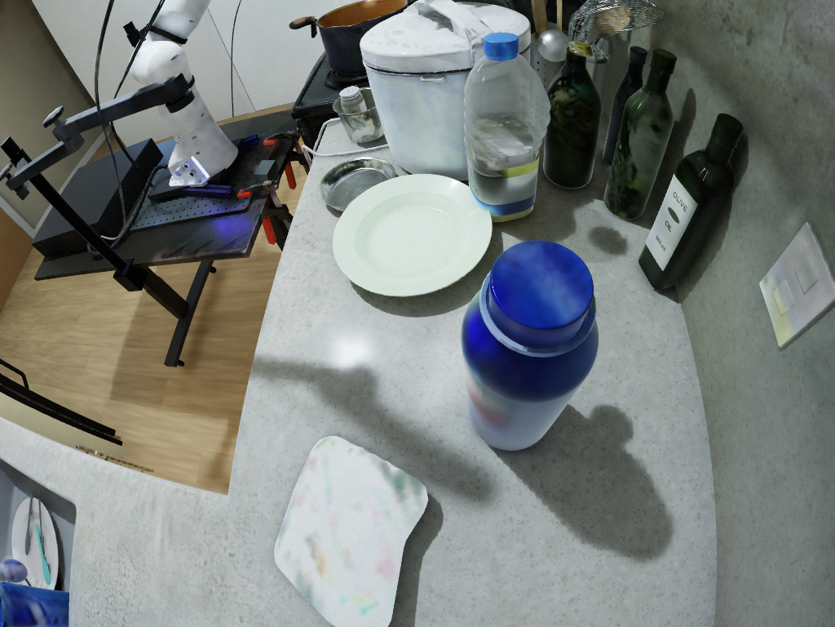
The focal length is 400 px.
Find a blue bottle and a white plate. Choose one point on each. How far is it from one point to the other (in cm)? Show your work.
Blue bottle: pixel (524, 289), depth ~ 21.1 cm
White plate: pixel (398, 238), depth ~ 59.2 cm
Gap in the image plane ~ 13.2 cm
Depth gap = 59.2 - 21.1 = 38.1 cm
Total distance = sqrt(gap in the image plane**2 + depth gap**2) = sqrt(13.2**2 + 38.1**2) = 40.3 cm
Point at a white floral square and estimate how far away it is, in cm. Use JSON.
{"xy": [337, 574], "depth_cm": 34.7}
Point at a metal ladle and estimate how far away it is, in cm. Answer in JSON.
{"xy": [551, 51], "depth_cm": 49.5}
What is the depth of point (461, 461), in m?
0.42
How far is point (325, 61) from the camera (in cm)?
92.8
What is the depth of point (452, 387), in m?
0.47
